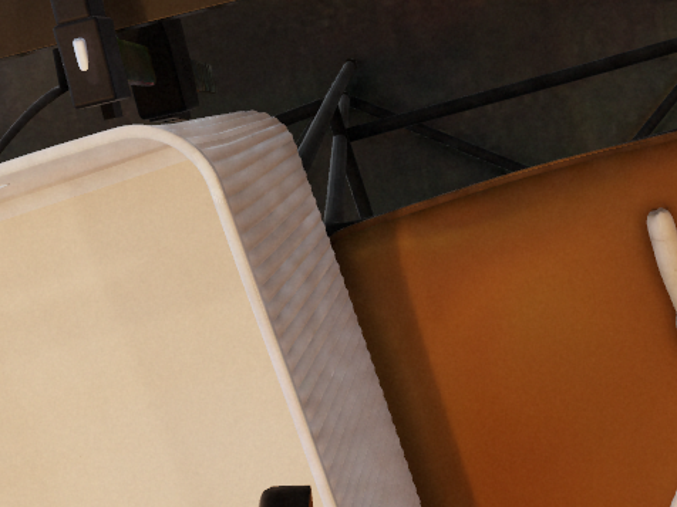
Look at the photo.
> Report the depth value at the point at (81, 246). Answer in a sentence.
It's 55.2 cm away.
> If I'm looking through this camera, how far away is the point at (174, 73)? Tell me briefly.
About 50.2 cm.
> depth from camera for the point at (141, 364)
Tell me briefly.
56.1 cm or so.
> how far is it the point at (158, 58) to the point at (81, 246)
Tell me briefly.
Just about 10.4 cm.
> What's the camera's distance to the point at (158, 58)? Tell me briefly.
Approximately 50.1 cm.
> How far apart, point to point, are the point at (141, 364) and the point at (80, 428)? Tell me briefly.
Around 4.8 cm.
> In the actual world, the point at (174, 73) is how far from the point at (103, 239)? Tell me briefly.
approx 9.4 cm
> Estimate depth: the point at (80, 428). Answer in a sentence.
The depth is 57.5 cm.
